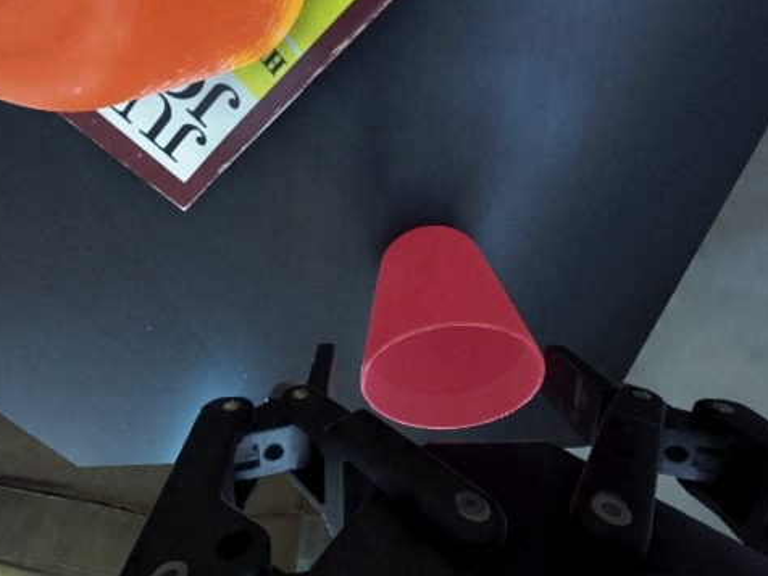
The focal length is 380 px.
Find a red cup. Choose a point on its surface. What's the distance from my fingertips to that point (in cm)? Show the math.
Where the fingertips would meet: pixel (433, 352), depth ≈ 16.9 cm
Red cup: pixel (478, 375), depth ≈ 19.3 cm
Forward = object depth - fingertip depth = 19.3 - 16.9 = 2.4 cm
Right of the fingertips ≈ 2.8 cm
Down from the fingertips ≈ 1.6 cm
Total distance = √(forward² + right² + down²) = √(2.4² + 2.8² + 1.6²) = 4.0 cm
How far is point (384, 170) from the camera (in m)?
0.18
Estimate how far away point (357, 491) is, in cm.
9.3
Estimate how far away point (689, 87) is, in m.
0.16
